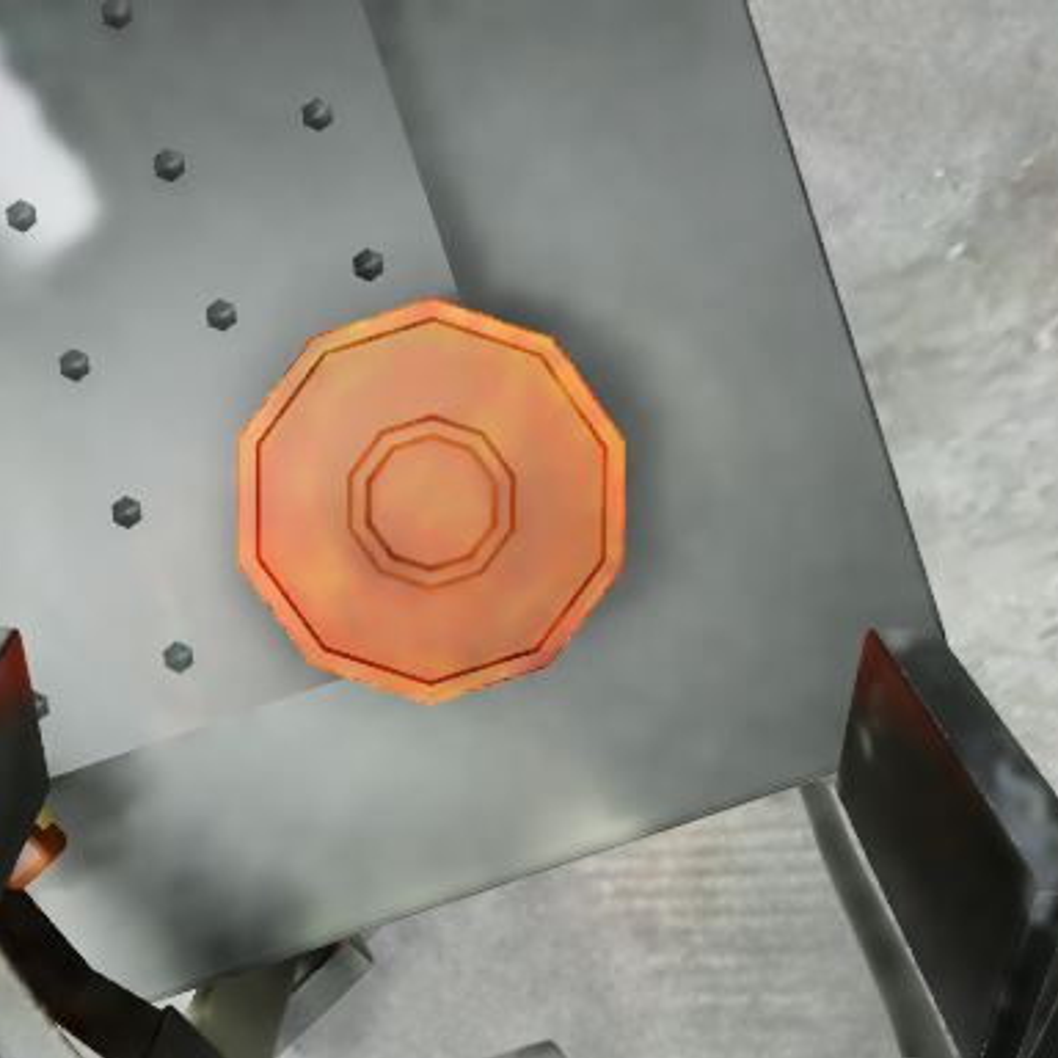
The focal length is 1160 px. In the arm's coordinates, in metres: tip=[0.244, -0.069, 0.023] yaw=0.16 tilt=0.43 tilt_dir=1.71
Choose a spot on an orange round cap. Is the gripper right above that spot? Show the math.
Orange round cap: at (467, 574)
Where the gripper would land: (437, 598)
Gap right in the image: about 0.005 m
Gap up in the image: about 0.004 m
Image right, in the arm's axes = (cos(yaw), sin(yaw)) = (cos(0.16), sin(0.16)) = (0.987, 0.159)
Image up, in the arm's axes = (-sin(yaw), cos(yaw)) = (-0.159, 0.987)
Move = gap right * image right + gap up * image up = 0.005 * (0.987, 0.159) + 0.004 * (-0.159, 0.987) = (0.004, 0.005) m
Target = tip + move = (0.244, -0.069) + (0.004, 0.005) = (0.248, -0.064) m
Length of the move = sqrt(0.004^2 + 0.005^2) = 0.006 m
Lined up (within 0.02 m)? 0.006 < 0.02, so yes
